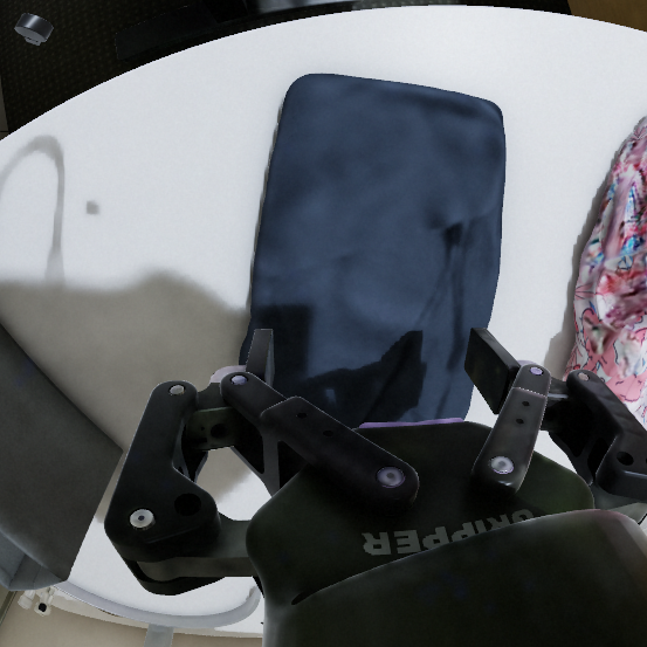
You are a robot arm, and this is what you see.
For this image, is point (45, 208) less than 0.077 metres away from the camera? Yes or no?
no

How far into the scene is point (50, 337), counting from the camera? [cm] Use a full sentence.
The camera sees point (50, 337) at a depth of 23.1 centimetres.

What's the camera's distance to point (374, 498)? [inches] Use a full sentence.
The range from the camera to point (374, 498) is 2.6 inches.

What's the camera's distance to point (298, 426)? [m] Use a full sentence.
The estimated depth of point (298, 426) from the camera is 0.085 metres.

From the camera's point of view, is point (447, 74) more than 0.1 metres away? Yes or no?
yes

